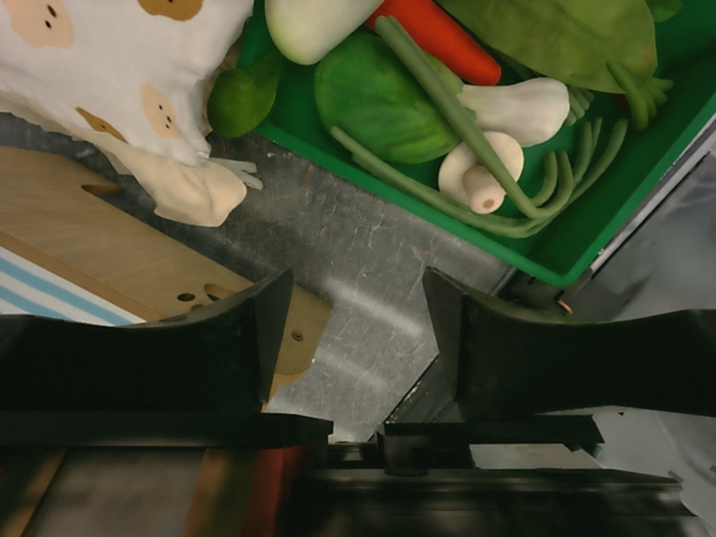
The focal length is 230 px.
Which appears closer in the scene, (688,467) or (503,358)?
(503,358)

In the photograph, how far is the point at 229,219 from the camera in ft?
1.00

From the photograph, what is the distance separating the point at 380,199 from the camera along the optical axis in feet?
0.93

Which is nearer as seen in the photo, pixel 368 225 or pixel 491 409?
pixel 491 409

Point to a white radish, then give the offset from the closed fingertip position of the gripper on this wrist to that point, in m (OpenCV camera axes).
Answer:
(292,29), offset (-0.049, -0.177, 0.034)

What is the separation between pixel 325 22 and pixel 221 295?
9.77 inches

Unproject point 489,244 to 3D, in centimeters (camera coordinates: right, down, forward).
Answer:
(12.8, -2.3, 22.7)

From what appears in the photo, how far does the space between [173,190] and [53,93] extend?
0.287 feet

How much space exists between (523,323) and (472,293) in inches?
1.30

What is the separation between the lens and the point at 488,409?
0.09m

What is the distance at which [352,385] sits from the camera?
1.190 feet

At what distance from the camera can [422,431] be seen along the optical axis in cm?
6.5

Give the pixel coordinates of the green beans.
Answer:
[431,78]

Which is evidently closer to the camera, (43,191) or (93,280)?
(93,280)

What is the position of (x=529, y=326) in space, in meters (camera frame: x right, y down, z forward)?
(0.045, 0.015, 0.061)

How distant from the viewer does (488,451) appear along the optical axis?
1.231ft

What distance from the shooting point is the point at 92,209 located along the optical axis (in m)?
0.23

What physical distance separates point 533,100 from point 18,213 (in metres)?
0.43

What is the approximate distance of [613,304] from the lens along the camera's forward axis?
29.2 cm
